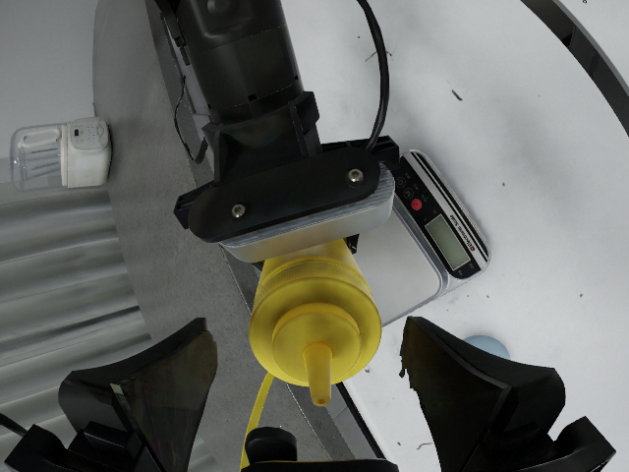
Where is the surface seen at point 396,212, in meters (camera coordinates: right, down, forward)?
(0.083, -0.023, 0.290)

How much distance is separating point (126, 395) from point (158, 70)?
632mm

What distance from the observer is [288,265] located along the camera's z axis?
0.458 feet

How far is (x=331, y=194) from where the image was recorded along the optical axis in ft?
0.353

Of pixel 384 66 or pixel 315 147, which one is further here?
pixel 315 147

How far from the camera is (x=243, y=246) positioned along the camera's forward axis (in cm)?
11.2

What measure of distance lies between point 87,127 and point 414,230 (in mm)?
991

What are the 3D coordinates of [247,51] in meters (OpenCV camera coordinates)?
(-0.031, -0.086, 0.117)

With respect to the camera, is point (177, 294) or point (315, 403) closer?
point (315, 403)

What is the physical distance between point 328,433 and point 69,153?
964mm

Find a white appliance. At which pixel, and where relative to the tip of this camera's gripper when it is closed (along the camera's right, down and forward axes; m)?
(47,159), offset (-0.781, -0.268, 0.478)

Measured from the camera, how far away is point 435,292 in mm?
275

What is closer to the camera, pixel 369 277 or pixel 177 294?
pixel 369 277

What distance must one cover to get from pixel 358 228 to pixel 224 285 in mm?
338

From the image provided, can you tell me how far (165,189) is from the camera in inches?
19.92

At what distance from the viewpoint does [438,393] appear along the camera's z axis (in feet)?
0.273

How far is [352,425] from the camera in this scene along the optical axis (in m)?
0.412

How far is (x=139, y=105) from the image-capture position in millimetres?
572
